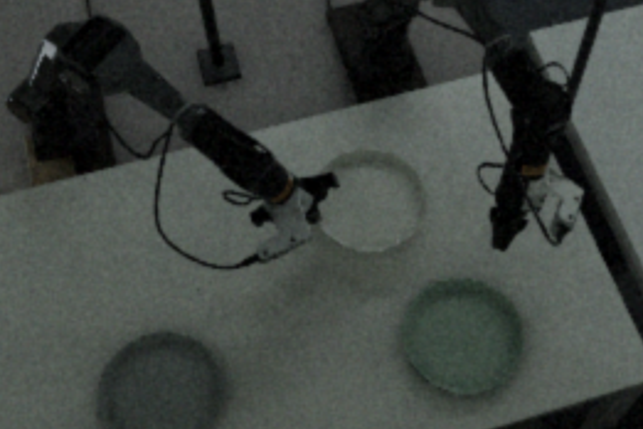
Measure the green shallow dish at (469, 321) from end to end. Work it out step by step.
Actual span ~ 18.6 cm
Endpoints: (401, 336), (524, 336)
Span in the image = 524 - 401 = 123 px
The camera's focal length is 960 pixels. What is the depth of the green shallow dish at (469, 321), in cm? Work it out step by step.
Distance = focal length * actual span / span in the image = 960 * 18.6 / 123 = 145.2 cm
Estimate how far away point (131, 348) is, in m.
1.456
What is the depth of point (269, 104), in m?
1.744
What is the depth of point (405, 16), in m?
1.626
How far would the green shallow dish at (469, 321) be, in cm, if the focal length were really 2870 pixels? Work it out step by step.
Distance = focal length * actual span / span in the image = 2870 * 18.6 / 123 = 434.0 cm
